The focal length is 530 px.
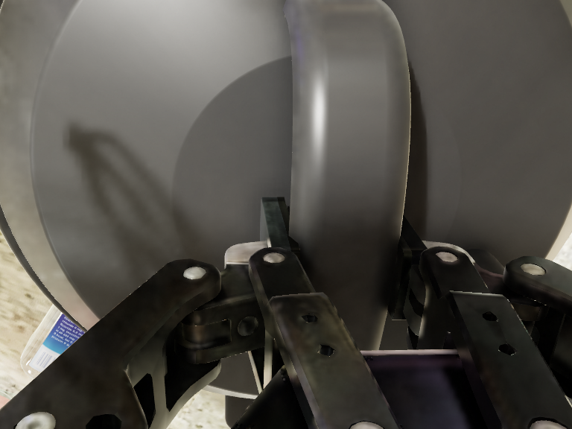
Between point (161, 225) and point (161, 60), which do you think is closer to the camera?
point (161, 60)

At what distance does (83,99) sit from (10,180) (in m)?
0.051

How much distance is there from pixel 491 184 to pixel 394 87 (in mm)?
79

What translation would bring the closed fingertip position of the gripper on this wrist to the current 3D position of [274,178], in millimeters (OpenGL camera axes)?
(-16, 15, -5)

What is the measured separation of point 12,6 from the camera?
0.568ft

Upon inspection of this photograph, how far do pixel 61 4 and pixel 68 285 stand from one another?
103mm

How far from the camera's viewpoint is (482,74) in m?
0.173

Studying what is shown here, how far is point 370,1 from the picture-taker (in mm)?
144

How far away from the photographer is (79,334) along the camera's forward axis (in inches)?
17.37

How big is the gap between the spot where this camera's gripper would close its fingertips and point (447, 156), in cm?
4.9

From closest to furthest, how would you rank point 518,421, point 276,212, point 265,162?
point 518,421 → point 276,212 → point 265,162

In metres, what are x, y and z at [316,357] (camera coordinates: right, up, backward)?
(0.005, -0.023, -0.085)

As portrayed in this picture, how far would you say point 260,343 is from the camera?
12.4 cm

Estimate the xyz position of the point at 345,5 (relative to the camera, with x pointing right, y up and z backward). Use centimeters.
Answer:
(1.6, 5.5, -14.0)

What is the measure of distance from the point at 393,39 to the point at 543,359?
0.082 m

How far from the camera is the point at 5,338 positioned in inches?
20.02

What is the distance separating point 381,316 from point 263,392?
6.6 centimetres

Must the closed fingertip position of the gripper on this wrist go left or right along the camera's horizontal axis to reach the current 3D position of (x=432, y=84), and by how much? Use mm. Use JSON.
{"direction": "right", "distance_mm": 34}

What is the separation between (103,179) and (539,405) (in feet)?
0.475

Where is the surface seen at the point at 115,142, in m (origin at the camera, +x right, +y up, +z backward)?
(-0.056, 0.024, -0.171)

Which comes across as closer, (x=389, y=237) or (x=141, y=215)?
(x=389, y=237)

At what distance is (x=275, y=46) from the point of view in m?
0.160

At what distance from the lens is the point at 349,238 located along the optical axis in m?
0.135

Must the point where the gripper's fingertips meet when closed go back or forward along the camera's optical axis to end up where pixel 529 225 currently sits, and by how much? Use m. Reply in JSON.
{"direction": "forward", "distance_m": 0.033}

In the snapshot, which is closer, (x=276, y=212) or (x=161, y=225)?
(x=276, y=212)

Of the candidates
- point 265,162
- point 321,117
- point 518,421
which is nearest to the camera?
point 518,421

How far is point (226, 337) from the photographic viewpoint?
0.397 feet
